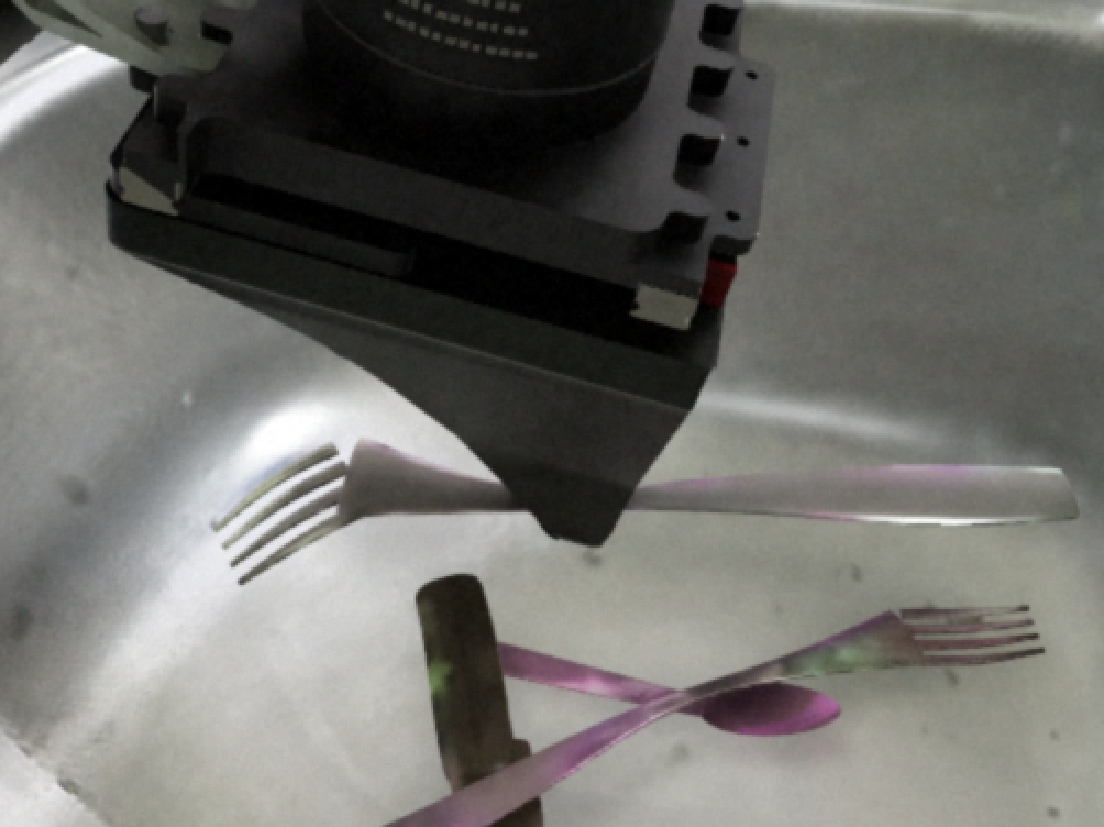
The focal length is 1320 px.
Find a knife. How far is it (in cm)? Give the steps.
Location: (469, 634)
Opposite edges: (431, 690), (503, 669)
Size in the image = sqrt((503 - 431)^2 + (690 - 669)^2) = 75 px
Actual size: about 2.2 cm
Distance from the camera = focal length * actual size / size in the image = 1320 * 2.2 / 75 = 38.7 cm
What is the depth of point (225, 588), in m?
0.43
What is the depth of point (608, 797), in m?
0.36
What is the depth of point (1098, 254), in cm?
34.3
